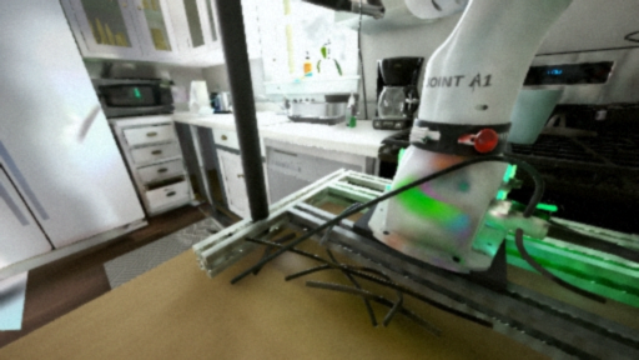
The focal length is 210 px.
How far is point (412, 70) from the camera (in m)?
0.930
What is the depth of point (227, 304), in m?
0.246
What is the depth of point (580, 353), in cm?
18.3
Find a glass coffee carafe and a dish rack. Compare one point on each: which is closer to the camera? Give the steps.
Glass coffee carafe: at (392, 100), depth ≈ 95.1 cm
Dish rack: at (338, 106), depth ≈ 110.4 cm
Depths: 95.1 < 110.4
Answer: glass coffee carafe
